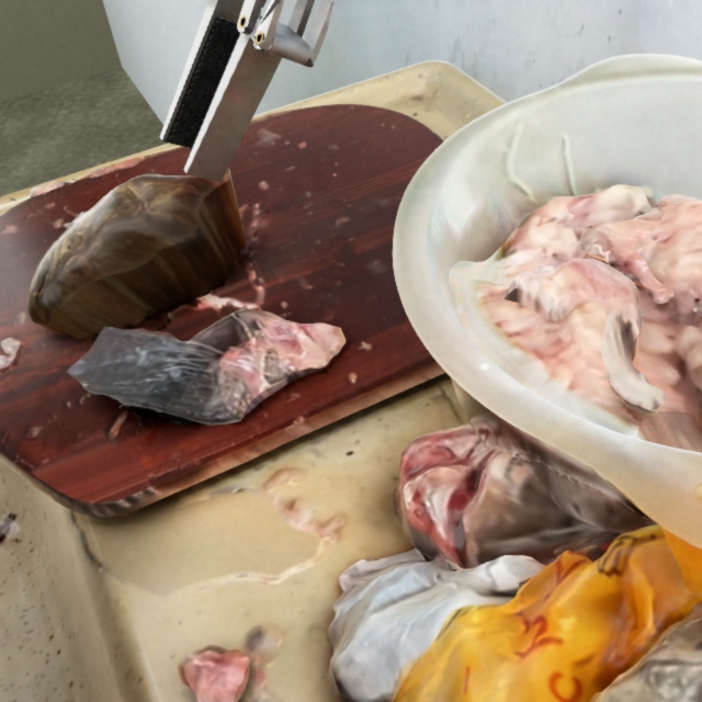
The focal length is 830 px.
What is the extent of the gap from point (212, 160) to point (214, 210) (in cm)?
4.0

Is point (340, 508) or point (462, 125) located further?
point (462, 125)

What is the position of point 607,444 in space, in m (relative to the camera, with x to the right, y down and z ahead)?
(0.087, 0.032, 0.281)

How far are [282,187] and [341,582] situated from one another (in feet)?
0.94

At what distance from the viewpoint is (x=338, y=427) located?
1.434 feet

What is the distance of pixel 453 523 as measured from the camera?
33.8 centimetres

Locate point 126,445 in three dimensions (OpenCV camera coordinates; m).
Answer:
(-0.111, 0.047, 0.410)

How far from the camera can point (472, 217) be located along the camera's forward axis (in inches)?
16.38

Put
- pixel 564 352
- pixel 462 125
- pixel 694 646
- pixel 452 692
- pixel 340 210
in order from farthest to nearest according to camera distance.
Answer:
pixel 462 125 > pixel 340 210 > pixel 564 352 > pixel 452 692 > pixel 694 646

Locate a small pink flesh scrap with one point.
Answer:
(215, 678)

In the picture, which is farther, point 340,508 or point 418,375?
point 418,375

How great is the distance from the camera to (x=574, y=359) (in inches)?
13.17

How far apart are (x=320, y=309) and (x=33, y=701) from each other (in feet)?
0.88

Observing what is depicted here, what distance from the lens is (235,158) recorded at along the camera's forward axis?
1.910 feet

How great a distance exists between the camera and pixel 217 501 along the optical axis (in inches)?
16.14

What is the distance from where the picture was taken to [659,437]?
354 mm

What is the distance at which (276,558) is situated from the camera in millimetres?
386

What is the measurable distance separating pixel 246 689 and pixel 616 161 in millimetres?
323
